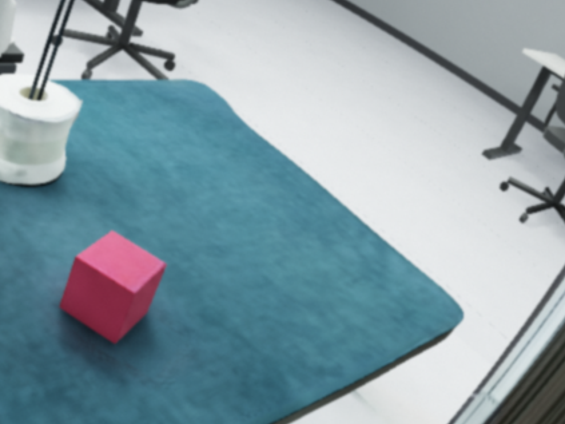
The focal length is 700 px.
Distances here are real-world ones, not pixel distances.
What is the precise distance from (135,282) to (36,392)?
0.145 metres

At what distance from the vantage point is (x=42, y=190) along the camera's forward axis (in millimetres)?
852

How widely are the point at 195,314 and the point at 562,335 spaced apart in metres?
0.589

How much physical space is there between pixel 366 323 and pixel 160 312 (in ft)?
0.954

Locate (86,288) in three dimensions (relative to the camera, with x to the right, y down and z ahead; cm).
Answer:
(-19.4, 7.7, 67.1)

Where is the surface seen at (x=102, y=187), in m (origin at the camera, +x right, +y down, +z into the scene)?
(-0.242, -0.032, 0.917)

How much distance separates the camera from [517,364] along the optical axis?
3.751ft

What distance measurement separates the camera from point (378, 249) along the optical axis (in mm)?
1098

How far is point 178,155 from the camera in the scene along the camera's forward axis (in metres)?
1.084

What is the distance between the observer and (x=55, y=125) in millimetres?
814

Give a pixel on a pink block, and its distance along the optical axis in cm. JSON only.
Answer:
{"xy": [126, 269], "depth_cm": 67.9}

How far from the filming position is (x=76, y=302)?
2.238 ft

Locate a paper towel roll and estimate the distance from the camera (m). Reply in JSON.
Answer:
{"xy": [4, 129], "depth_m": 0.796}

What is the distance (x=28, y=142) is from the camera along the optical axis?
0.809 m

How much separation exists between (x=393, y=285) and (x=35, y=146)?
0.544 metres

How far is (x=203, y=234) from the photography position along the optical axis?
92.6 cm
